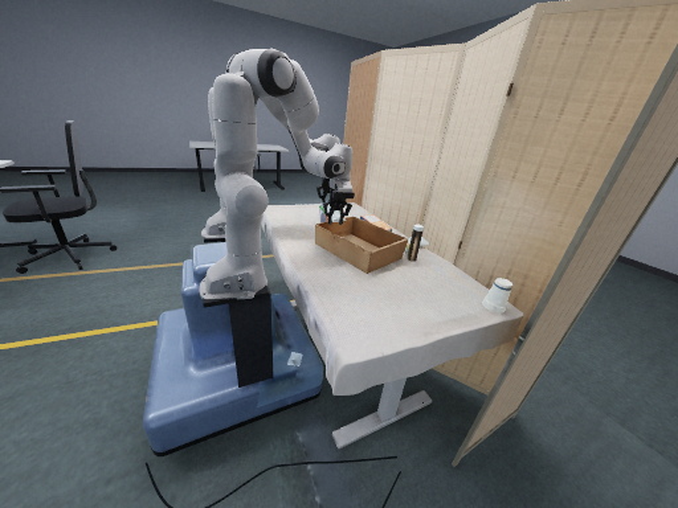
depth from camera for the white bottle @ column 498, row 295
Report lengths in meters. Leave out the unit. 0.933
From this vantage point, how far off is the spot at column 146, row 427 (meters)? Leave out the unit. 0.943
From the camera, how far is the spot at column 429, row 140 (meters)? Leave out the unit. 1.557
I want to know how far the cardboard box @ column 344, row 244 is from the white bottle @ column 498, row 295. Report lengths in meters. Leave out the unit. 0.615
